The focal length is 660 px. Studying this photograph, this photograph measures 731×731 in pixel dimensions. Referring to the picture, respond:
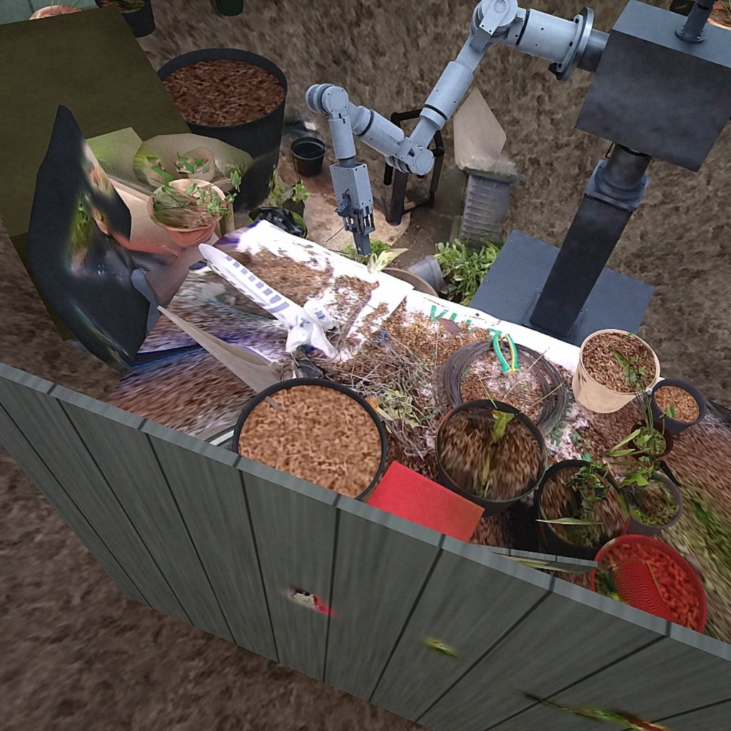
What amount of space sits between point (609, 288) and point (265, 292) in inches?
55.30

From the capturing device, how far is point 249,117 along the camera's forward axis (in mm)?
2802

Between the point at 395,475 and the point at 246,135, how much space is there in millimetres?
1938

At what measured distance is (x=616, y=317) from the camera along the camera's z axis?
2368mm

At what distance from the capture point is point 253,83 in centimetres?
294.0

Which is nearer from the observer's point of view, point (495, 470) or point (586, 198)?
point (495, 470)

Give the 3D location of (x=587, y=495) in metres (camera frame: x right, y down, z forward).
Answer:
(0.475, 0.277, 1.419)

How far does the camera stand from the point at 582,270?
80.03 inches

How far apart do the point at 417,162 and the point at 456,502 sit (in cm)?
84.7

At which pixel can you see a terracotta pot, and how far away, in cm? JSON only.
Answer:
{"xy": [198, 219], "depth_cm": 186.7}

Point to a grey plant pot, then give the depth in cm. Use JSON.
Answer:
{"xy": [648, 490], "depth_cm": 146.5}

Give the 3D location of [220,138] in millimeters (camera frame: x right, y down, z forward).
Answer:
(-594, -934, 2729)

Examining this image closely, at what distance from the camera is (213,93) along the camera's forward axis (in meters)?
2.879

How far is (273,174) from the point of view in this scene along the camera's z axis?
309.6 cm

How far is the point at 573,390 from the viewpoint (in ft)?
5.505

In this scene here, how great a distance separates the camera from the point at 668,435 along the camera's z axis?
156.6cm

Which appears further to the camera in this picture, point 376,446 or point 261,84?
point 261,84

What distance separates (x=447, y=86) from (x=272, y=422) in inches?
37.42

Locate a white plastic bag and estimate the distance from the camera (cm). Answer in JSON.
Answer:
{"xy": [315, 338], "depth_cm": 166.9}

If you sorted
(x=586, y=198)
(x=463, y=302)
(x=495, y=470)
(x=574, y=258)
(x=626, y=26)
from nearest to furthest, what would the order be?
1. (x=495, y=470)
2. (x=626, y=26)
3. (x=586, y=198)
4. (x=574, y=258)
5. (x=463, y=302)

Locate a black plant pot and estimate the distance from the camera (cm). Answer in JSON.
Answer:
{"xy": [500, 466], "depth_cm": 141.2}

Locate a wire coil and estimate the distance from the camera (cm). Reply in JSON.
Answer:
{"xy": [454, 390], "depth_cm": 164.6}
